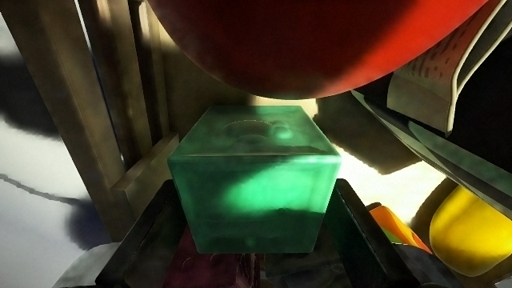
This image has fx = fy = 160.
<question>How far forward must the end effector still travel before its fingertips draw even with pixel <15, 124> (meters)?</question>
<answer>0.036 meters</answer>
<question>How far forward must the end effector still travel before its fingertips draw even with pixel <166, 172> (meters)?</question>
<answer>0.014 meters</answer>
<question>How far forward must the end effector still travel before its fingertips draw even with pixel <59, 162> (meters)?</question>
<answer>0.036 meters</answer>
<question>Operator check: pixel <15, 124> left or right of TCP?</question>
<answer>left</answer>
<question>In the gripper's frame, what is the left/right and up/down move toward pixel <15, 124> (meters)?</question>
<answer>0.153 meters to the left, then 0.016 meters up</answer>
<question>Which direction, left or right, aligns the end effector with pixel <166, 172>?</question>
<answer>left</answer>
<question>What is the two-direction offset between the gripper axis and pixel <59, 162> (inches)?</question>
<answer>5.6 inches to the left, then 0.5 inches down</answer>
